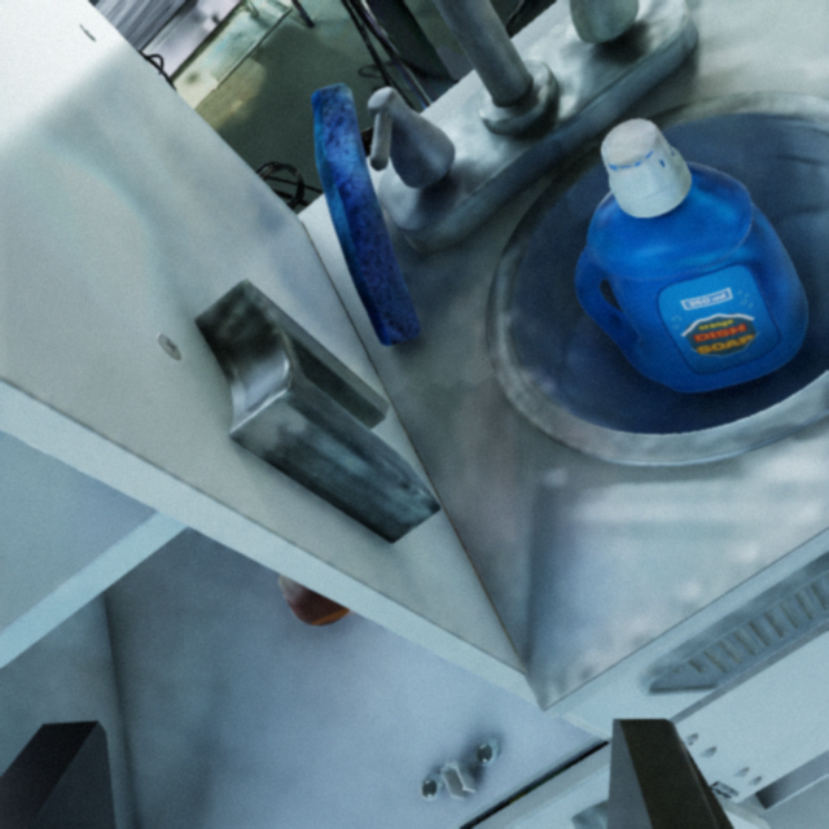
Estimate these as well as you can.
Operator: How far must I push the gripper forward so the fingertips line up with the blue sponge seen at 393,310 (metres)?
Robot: 0.273 m
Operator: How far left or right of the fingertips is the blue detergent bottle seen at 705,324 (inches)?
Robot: 4.5 in right
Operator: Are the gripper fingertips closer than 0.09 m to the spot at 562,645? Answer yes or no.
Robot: no
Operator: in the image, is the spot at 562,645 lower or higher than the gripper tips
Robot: higher
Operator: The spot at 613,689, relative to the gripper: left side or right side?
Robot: right
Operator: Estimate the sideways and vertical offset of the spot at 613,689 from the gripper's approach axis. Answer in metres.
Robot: 0.074 m right / 0.108 m down
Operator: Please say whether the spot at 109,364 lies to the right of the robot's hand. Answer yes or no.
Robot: no
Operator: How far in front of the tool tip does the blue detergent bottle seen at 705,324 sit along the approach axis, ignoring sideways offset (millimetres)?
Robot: 239 mm
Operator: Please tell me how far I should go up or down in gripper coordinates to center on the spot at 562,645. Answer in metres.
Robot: 0.086 m down
